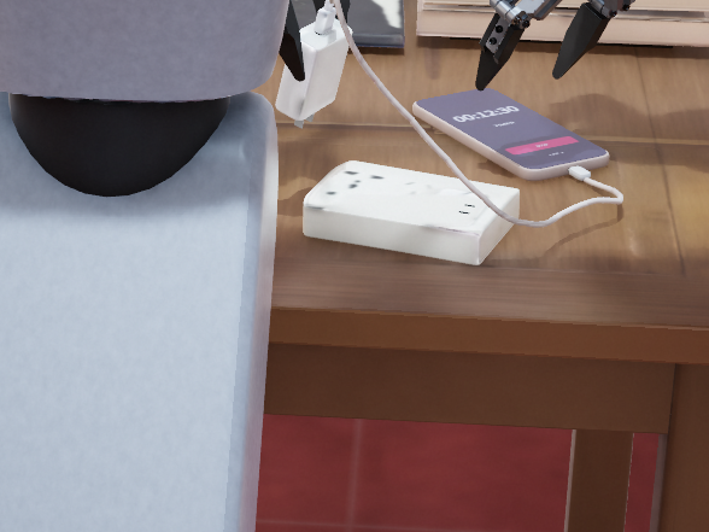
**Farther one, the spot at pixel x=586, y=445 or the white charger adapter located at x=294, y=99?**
spot at pixel x=586, y=445

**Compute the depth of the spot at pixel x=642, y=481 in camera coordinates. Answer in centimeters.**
262

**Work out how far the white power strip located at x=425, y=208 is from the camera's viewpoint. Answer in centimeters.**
149

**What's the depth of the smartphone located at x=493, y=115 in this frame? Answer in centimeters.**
168

